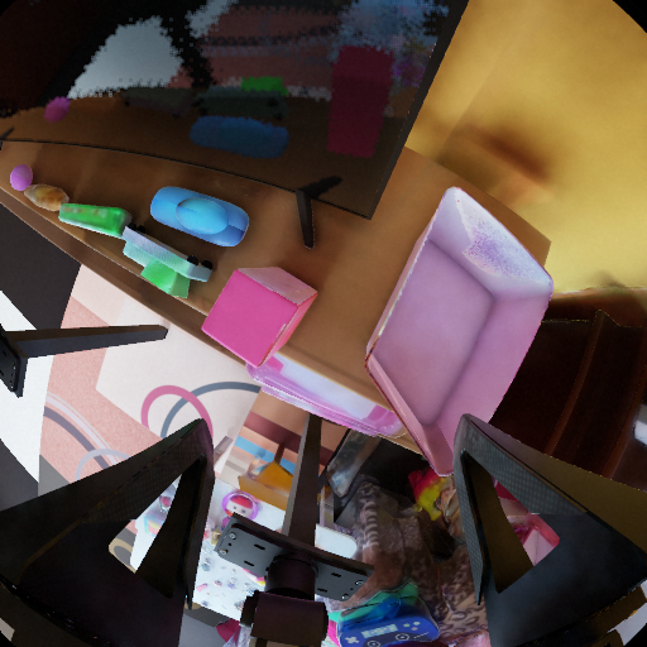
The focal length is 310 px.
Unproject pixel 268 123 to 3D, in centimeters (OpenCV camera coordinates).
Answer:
(-3.9, -14.2, 18.4)

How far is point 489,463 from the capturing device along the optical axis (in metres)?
0.069

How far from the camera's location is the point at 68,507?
0.120 ft

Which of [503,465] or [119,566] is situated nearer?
[119,566]

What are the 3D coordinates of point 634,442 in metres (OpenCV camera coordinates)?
(0.488, 0.187, 0.276)

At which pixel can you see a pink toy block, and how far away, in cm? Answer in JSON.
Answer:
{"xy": [249, 326], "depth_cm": 22.4}

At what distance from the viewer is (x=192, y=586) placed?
6.2 cm

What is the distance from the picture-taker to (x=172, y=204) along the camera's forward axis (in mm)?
303

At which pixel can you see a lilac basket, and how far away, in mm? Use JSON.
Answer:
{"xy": [450, 291], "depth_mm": 331}

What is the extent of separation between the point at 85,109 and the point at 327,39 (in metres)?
0.286

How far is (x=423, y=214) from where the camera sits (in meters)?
0.333

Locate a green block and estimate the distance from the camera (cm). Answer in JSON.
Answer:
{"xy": [118, 217], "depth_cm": 30.5}

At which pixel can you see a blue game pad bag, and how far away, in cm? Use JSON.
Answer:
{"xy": [391, 610], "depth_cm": 45.4}

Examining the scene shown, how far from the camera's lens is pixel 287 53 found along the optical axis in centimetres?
11.0

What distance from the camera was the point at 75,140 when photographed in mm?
291

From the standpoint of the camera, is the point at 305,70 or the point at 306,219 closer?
the point at 305,70

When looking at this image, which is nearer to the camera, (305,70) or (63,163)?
(305,70)

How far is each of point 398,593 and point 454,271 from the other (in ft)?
2.333

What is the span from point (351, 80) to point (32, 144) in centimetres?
67.7

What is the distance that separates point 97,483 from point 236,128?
0.800ft

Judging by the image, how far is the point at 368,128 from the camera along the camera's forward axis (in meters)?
0.157
